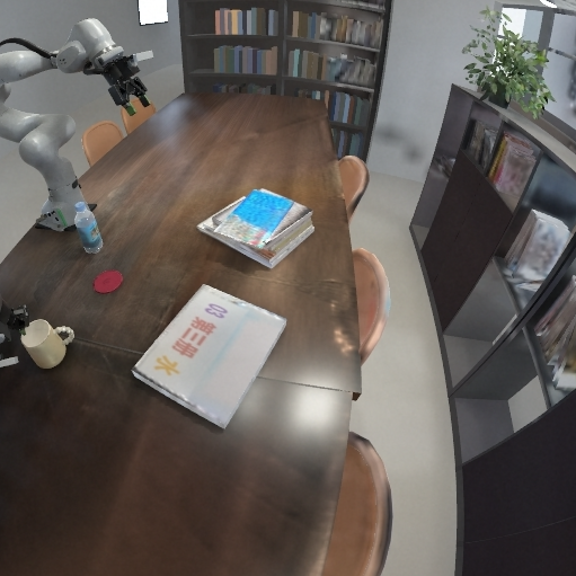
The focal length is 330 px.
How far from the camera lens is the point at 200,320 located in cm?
74.8

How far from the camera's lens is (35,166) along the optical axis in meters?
0.769

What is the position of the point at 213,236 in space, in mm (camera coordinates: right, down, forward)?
(-229, -163, 1004)

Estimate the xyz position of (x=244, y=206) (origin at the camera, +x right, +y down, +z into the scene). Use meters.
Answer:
(-0.131, -0.251, 0.997)

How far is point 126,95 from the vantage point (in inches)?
28.65

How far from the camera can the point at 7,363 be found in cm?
41.4

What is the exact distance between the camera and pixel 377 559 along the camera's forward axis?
425mm

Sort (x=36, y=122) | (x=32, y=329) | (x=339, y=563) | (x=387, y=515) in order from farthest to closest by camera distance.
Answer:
(x=36, y=122) > (x=32, y=329) > (x=339, y=563) > (x=387, y=515)

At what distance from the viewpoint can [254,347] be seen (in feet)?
2.347

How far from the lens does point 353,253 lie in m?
1.067

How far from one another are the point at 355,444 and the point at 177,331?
0.464 m

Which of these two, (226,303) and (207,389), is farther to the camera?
(226,303)

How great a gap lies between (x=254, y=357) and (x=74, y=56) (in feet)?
3.075

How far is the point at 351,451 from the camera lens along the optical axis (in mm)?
647

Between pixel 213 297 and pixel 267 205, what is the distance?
37.0 cm

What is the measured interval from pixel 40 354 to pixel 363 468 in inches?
29.38

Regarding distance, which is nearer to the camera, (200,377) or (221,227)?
(200,377)
